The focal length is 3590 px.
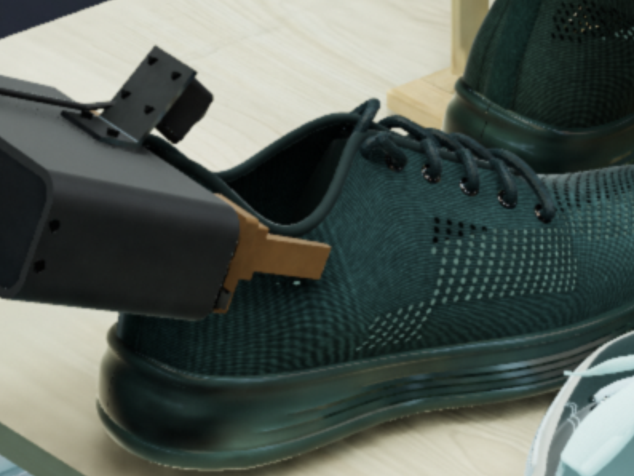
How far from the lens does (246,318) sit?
4.464 feet

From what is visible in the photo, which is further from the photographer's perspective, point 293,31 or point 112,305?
point 293,31

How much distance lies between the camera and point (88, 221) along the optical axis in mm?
1243

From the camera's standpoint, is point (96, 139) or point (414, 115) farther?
point (414, 115)

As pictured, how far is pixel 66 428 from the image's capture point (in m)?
1.422

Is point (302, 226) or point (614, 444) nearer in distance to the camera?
point (614, 444)

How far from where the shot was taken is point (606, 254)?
143.5cm

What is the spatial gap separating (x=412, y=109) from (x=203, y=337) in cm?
32.4

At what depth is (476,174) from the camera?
1.410 m

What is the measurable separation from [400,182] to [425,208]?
0.56 inches

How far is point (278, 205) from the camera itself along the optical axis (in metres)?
1.434

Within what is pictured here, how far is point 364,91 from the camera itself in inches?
66.51

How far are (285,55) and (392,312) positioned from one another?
0.362m

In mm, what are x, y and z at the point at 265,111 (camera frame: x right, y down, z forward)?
(-24, -59, 1673)

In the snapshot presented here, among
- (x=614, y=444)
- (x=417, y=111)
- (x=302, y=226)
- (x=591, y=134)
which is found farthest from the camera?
(x=417, y=111)

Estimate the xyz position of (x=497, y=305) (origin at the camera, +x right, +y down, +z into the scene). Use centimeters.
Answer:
(7.1, 2.7, 140.7)

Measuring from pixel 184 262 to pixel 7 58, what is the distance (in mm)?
470

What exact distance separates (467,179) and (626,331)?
93mm

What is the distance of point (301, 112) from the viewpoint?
5.481 feet

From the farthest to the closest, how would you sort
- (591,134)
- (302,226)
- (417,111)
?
(417,111) → (591,134) → (302,226)

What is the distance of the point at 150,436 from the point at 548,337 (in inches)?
6.54

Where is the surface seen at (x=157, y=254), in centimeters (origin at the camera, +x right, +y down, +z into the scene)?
(-5.6, 0.6, 126.8)

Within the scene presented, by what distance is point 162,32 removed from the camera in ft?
5.743
